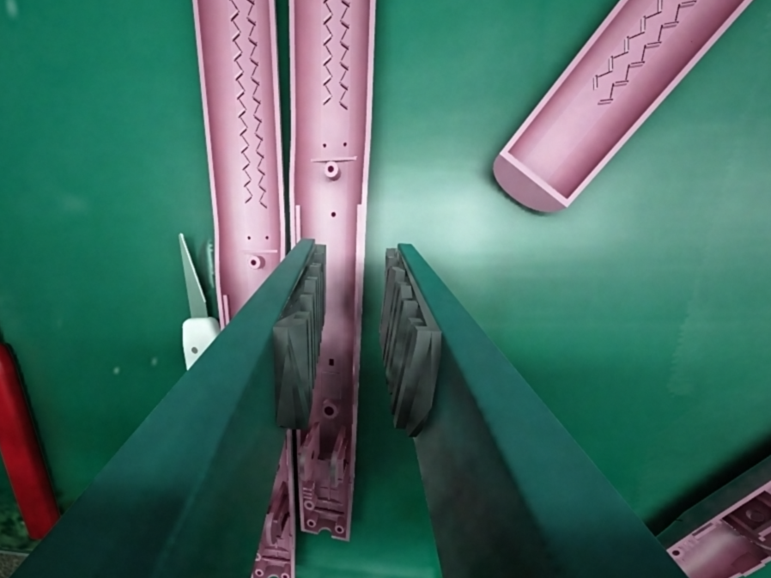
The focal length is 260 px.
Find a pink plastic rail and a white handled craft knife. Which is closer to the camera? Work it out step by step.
Pink plastic rail: at (633, 53), depth ≈ 8.1 cm
White handled craft knife: at (198, 337), depth ≈ 11.3 cm
Depths: 8.1 < 11.3
Closer: pink plastic rail
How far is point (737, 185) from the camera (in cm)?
8.6
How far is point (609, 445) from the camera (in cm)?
10.7
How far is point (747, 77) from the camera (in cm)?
8.1
